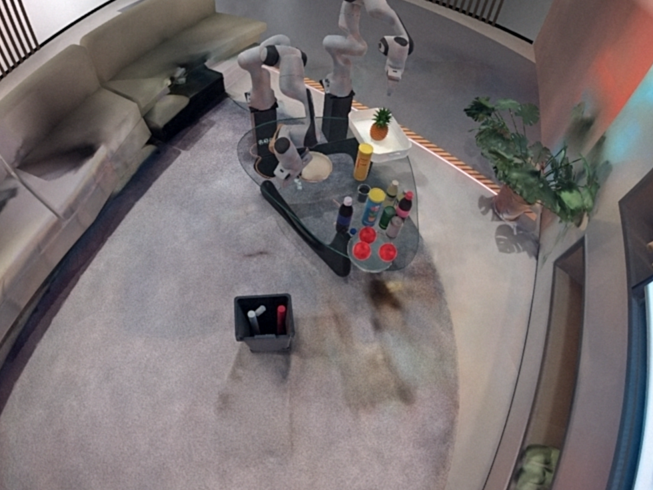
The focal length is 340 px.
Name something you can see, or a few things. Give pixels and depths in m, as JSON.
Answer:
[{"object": "pineapple", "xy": [382, 127], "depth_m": 1.732}, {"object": "yellow tea caddy", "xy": [365, 151], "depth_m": 1.520}, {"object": "blue tea caddy", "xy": [375, 209], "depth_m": 1.427}, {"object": "potted plant", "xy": [512, 153], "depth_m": 1.653}, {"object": "black litter bin", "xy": [274, 327], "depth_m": 1.639}]

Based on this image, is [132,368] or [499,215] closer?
[132,368]

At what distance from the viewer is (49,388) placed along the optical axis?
1336 millimetres

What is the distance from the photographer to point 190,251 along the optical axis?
6.023 ft

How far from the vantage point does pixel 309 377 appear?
5.119 ft

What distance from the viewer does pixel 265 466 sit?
1.327 m

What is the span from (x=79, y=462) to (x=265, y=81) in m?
2.285

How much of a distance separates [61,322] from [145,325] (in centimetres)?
57.6

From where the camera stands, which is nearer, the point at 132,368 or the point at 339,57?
the point at 132,368

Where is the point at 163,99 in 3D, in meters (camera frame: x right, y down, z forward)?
(-1.216, -1.084, 2.215)

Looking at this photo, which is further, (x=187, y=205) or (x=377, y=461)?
(x=187, y=205)

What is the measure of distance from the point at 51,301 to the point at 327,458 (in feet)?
5.861

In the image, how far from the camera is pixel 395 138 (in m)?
1.867

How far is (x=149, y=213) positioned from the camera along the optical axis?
193.7cm

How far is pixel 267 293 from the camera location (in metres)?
1.757

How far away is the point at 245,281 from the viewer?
70.01 inches

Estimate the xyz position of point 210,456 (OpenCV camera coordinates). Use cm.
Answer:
(-53.3, 97.7, 131.9)

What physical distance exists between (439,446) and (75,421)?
185.6cm
